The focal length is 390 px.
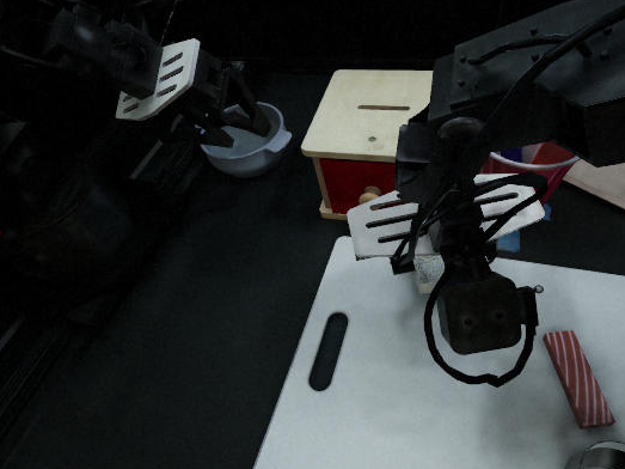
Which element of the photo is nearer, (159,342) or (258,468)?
(258,468)

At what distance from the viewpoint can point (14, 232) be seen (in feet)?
1.348

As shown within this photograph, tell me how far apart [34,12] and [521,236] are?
0.683 meters

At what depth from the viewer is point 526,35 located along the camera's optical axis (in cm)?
17.1

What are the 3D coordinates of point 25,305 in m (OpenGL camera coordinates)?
(-0.309, -0.078, -0.450)

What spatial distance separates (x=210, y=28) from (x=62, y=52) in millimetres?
465

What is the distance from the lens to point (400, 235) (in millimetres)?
306

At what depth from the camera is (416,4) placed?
0.567 metres

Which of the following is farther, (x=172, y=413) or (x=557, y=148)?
(x=172, y=413)

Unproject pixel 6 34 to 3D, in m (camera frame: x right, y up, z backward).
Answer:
(-0.219, 0.144, -0.304)

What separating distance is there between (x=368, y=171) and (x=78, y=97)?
19.60 inches

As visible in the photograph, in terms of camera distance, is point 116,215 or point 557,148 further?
point 116,215

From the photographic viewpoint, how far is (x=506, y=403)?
31.3 cm

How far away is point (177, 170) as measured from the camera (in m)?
0.579

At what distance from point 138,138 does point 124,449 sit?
1.595ft

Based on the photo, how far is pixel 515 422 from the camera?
0.303 m

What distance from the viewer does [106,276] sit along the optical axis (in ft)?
1.483
